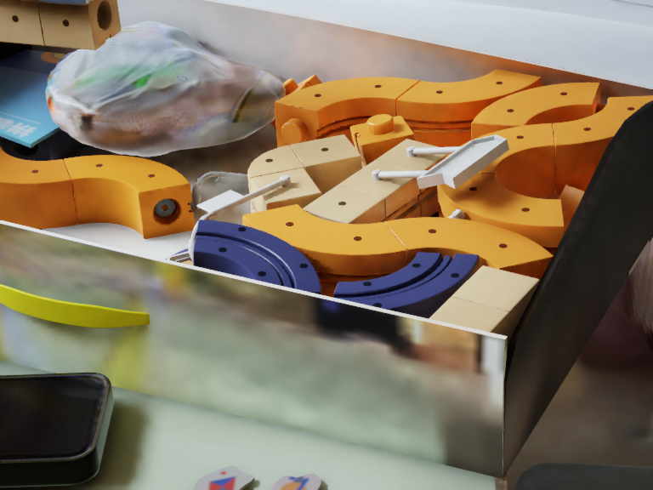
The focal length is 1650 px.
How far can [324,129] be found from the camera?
1.051 metres

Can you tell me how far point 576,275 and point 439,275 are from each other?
7.5cm

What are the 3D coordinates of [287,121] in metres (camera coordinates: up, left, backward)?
(0.079, 0.025, -1.051)

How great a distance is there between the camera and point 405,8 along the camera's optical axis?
3.901 ft

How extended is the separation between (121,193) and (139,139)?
4.5 cm

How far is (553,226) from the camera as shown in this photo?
0.883m

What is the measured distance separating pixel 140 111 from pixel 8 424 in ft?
0.935

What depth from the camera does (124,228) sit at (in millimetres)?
1057

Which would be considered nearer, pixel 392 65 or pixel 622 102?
pixel 622 102

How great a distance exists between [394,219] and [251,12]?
25.9 centimetres

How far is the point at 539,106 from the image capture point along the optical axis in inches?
40.35

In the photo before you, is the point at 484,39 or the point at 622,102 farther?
the point at 484,39

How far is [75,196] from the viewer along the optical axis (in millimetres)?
1053

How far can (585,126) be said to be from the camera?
0.995 meters

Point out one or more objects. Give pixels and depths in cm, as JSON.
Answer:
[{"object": "box", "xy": [101, 292], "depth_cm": 87.6}]

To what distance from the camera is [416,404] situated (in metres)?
0.815

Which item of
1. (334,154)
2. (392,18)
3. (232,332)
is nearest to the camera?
(232,332)

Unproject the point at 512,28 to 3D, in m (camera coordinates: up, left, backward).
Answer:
(0.151, -0.130, -1.156)
